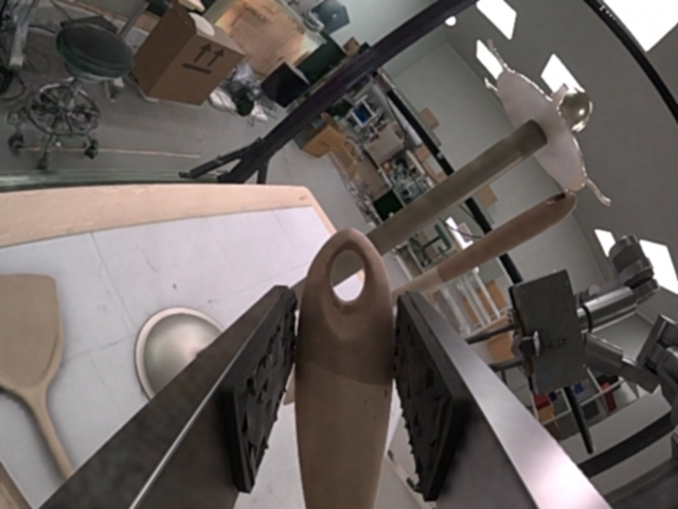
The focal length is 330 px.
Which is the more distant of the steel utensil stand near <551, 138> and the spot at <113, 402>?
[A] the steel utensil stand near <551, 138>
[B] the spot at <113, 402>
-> [B] the spot at <113, 402>
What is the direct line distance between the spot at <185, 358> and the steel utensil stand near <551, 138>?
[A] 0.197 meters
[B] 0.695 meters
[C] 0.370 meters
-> [C] 0.370 meters
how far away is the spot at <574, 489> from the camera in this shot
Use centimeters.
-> 1.8 centimeters
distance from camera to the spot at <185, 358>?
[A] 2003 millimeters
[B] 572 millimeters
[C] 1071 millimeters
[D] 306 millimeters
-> [D] 306 millimeters
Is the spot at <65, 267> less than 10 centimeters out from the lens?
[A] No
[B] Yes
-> [A] No
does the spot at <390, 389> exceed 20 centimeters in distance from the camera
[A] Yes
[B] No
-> [B] No
